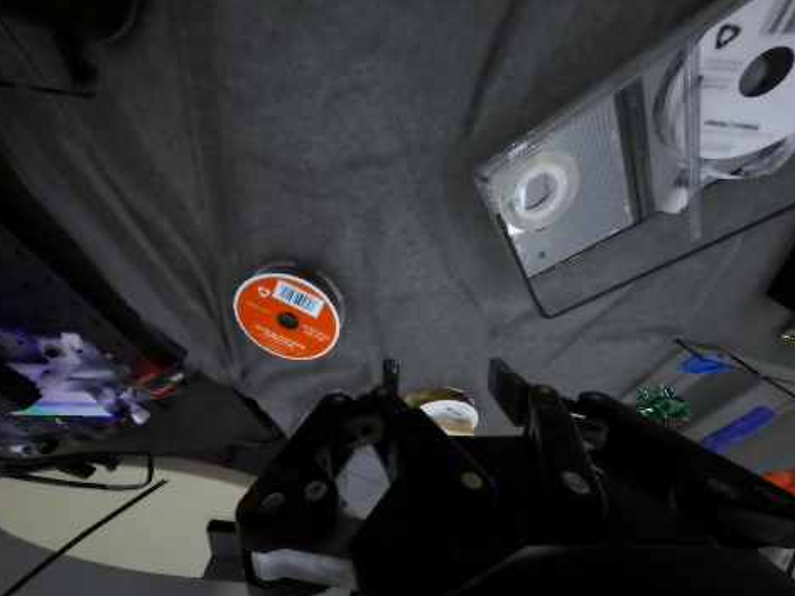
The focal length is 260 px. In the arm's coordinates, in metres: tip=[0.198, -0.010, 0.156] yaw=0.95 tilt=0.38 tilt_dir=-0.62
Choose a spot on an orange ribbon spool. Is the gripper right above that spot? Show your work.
Orange ribbon spool: at (262, 316)
Spot straight below the gripper: (424, 289)
Offset right in the image ~ -0.154 m
Offset up in the image ~ -0.019 m
Image right, in the arm's axes = (cos(yaw), sin(yaw)) = (cos(0.95), sin(0.95)) = (0.582, 0.813)
Image up, in the arm's axes = (-sin(yaw), cos(yaw)) = (-0.813, 0.582)
Move = offset right * image right + offset up * image up = -0.154 * (0.582, 0.813) + (-0.019) * (-0.813, 0.582) = (-0.074, -0.136) m
New position = tip + move = (0.198, -0.010) + (-0.074, -0.136) = (0.124, -0.146) m
Distance to move = sqrt((-0.074)**2 + (-0.136)**2) = 0.155 m
Lined up (within 0.02 m)? 0.155 >= 0.02, so no
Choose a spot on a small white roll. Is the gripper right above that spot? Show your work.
Small white roll: at (559, 191)
Spot straight below the gripper: (424, 289)
Offset right in the image ~ 0.088 m
Offset up in the image ~ 0.094 m
Image right, in the arm's axes = (cos(yaw), sin(yaw)) = (cos(0.95), sin(0.95)) = (0.582, 0.813)
Image up, in the arm's axes = (-sin(yaw), cos(yaw)) = (-0.813, 0.582)
Move = offset right * image right + offset up * image up = 0.088 * (0.582, 0.813) + 0.094 * (-0.813, 0.582) = (-0.025, 0.126) m
New position = tip + move = (0.198, -0.010) + (-0.025, 0.126) = (0.173, 0.116) m
Distance to move = sqrt((-0.025)**2 + 0.126**2) = 0.128 m
Lined up (within 0.02 m)? 0.128 >= 0.02, so no
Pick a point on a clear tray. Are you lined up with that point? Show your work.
Clear tray: at (654, 167)
Spot straight below the gripper: (424, 289)
Offset right in the image ~ 0.151 m
Offset up in the image ~ 0.109 m
Image right, in the arm's axes = (cos(yaw), sin(yaw)) = (cos(0.95), sin(0.95)) = (0.582, 0.813)
Image up, in the arm's axes = (-sin(yaw), cos(yaw)) = (-0.813, 0.582)
Move = offset right * image right + offset up * image up = 0.151 * (0.582, 0.813) + 0.109 * (-0.813, 0.582) = (-0.001, 0.186) m
New position = tip + move = (0.198, -0.010) + (-0.001, 0.186) = (0.197, 0.176) m
Distance to move = sqrt((-0.001)**2 + 0.186**2) = 0.186 m
Lined up (within 0.02 m)? 0.186 >= 0.02, so no
